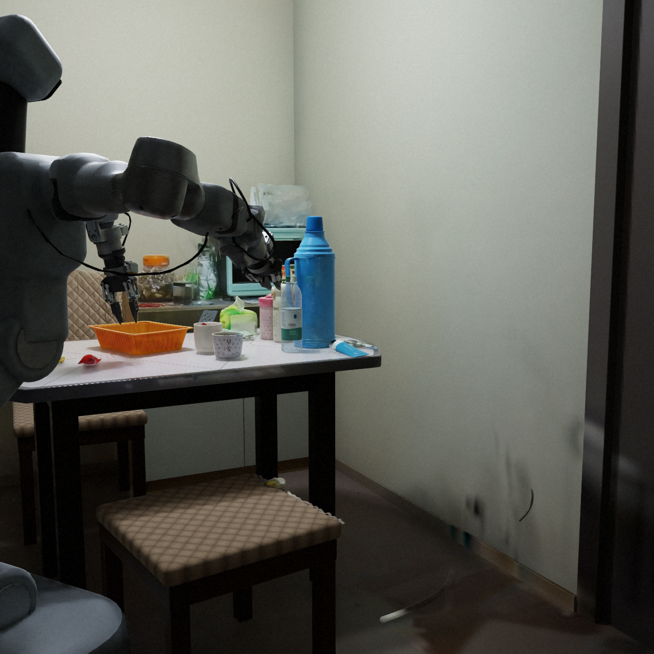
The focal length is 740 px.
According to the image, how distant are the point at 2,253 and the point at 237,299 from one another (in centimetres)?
110.5

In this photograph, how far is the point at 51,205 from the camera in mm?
1392

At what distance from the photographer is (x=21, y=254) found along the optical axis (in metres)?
1.38

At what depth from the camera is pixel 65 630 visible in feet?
4.72

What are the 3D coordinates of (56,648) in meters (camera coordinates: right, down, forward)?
(-0.503, 0.598, 1.380)

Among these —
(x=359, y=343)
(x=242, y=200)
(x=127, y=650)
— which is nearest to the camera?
(x=242, y=200)

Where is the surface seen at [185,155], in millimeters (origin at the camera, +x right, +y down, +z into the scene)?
(-212, -258, 1115)

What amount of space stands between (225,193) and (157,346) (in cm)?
90.2

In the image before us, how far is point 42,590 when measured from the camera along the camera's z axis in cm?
159.6

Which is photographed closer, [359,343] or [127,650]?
[127,650]

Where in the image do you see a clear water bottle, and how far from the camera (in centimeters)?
(294, 333), 207.4 centimeters

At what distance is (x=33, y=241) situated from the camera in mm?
1396

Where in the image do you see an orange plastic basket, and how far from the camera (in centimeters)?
[122, 335], 206.2 centimeters

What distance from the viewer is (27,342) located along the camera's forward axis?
4.761ft

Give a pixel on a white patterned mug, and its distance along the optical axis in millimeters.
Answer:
[231, 348], 1963 millimeters

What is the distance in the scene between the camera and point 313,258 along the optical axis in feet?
6.97

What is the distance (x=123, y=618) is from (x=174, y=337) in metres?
0.81

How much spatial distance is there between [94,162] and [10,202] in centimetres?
18.3

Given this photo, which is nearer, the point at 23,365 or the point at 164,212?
the point at 164,212

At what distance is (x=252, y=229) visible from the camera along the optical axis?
1.44 meters
